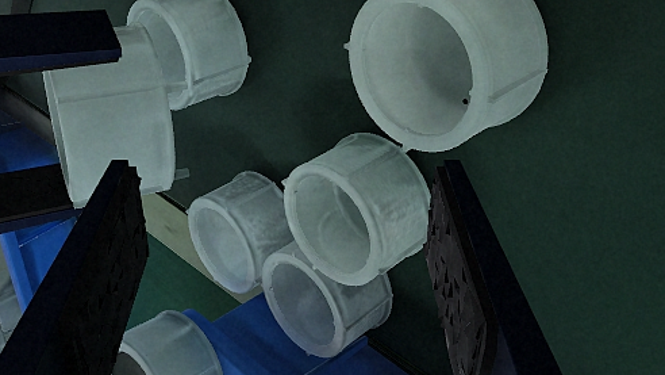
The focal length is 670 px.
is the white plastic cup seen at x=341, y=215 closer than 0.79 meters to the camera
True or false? true
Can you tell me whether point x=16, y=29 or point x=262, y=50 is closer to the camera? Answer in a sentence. Comparing point x=16, y=29 and point x=262, y=50, the smaller distance from the camera belongs to point x=16, y=29.
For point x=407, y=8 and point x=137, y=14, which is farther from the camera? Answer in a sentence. In this photo, of point x=407, y=8 and point x=137, y=14, the more distant one is point x=137, y=14.
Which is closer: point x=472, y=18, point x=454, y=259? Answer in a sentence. Point x=472, y=18 and point x=454, y=259 differ in depth, and the closer of them is point x=454, y=259.
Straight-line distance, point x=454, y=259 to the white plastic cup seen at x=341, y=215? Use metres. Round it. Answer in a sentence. The vector from point x=454, y=259 to the white plastic cup seen at x=341, y=215 has a length of 0.23 meters.
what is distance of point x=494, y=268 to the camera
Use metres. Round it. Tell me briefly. The camera sees point x=494, y=268 at a depth of 0.12 meters.
